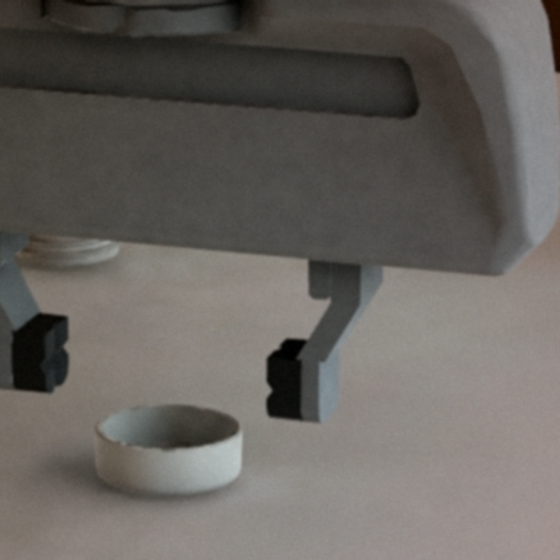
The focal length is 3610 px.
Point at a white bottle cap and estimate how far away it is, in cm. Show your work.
Pixel: (177, 464)
Endpoints: (96, 449), (240, 449)
Apparent size = 240 - 96 = 144 px
True size: about 3.8 cm
Depth = focal length * true size / apparent size = 3610 * 3.8 / 144 = 95.3 cm
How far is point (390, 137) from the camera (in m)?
0.89
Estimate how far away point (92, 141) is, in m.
0.91
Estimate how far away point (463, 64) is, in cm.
86.6
